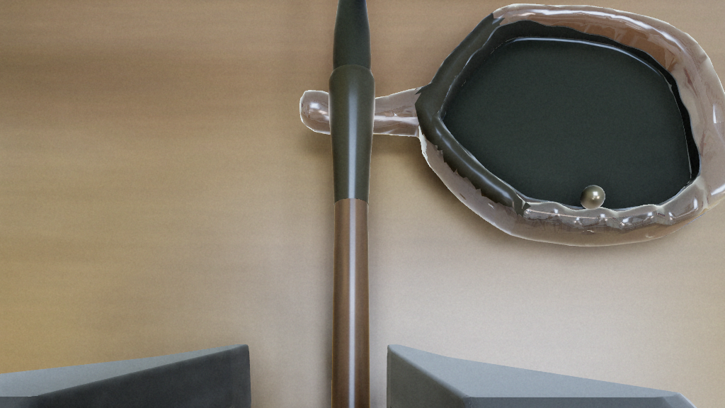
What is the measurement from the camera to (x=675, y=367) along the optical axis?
14.7cm

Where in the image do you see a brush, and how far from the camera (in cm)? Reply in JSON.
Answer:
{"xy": [348, 153], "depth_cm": 14.6}

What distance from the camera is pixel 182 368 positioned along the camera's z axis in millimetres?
81

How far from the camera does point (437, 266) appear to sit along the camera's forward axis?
160mm

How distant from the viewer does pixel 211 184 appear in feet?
0.563

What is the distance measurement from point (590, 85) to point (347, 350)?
0.323 feet

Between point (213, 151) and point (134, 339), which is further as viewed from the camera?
point (213, 151)

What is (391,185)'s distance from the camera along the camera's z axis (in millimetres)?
170

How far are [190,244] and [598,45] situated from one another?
0.407 feet

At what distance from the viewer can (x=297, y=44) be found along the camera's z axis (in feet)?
0.635

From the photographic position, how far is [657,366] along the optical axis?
0.483 feet

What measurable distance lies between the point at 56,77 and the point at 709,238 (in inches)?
7.43

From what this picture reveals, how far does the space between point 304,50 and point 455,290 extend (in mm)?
87

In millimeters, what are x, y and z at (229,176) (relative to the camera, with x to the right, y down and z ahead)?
(-36, -7, 172)

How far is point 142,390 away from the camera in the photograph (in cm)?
6.9

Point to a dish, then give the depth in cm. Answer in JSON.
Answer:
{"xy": [600, 105], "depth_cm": 16.7}

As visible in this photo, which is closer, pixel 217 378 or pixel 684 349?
pixel 217 378

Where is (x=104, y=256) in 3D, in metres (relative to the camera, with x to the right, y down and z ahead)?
(-0.066, 0.014, 0.162)

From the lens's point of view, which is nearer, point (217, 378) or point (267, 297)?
point (217, 378)
